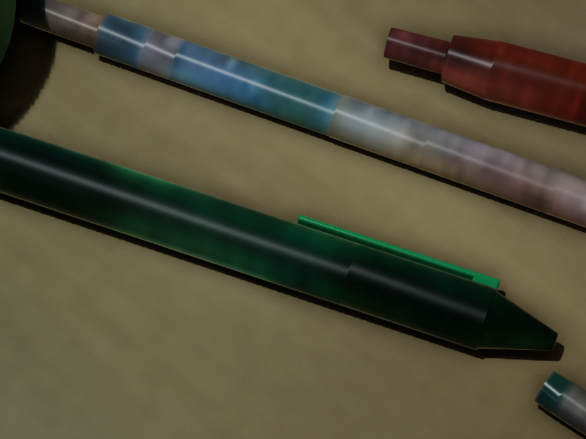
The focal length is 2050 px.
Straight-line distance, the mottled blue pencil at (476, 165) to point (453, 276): 2.4 cm.
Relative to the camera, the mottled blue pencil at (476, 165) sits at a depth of 39.0 cm.
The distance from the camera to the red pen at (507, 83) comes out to 39.5 cm.
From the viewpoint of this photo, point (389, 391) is 38.0 cm away.
